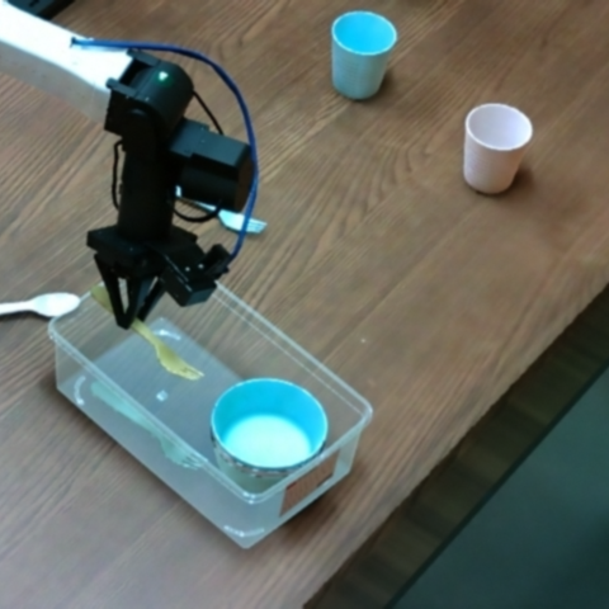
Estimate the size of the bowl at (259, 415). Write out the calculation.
True size ≈ 11.8 cm
Opposite edges: (211, 425), (327, 425)
Apparent size = 327 − 211 = 116 px
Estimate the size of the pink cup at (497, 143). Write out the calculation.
True size ≈ 10.1 cm
Opposite edges: (494, 192), (500, 105)
Apparent size = √((500 − 494)² + (192 − 105)²) = 87 px
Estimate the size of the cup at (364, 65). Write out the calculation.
True size ≈ 10.1 cm
Opposite edges: (364, 12), (364, 97)
Apparent size = 97 − 12 = 85 px
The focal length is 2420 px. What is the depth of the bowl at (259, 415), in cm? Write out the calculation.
Depth = focal length × true size / apparent size = 2420 × 11.8 / 116 = 246.2 cm
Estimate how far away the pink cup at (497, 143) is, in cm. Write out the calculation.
Depth = focal length × true size / apparent size = 2420 × 10.1 / 87 = 280.9 cm
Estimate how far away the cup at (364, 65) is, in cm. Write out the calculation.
Depth = focal length × true size / apparent size = 2420 × 10.1 / 85 = 287.6 cm
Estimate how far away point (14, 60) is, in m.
2.355
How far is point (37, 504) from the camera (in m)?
2.469
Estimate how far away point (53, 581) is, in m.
2.405
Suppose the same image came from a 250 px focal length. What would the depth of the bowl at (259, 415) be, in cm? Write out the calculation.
Depth = focal length × true size / apparent size = 250 × 11.8 / 116 = 25.4 cm
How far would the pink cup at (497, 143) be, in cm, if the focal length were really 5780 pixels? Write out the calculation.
Depth = focal length × true size / apparent size = 5780 × 10.1 / 87 = 671.0 cm
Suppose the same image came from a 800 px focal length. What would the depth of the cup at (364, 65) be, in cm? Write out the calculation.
Depth = focal length × true size / apparent size = 800 × 10.1 / 85 = 95.1 cm
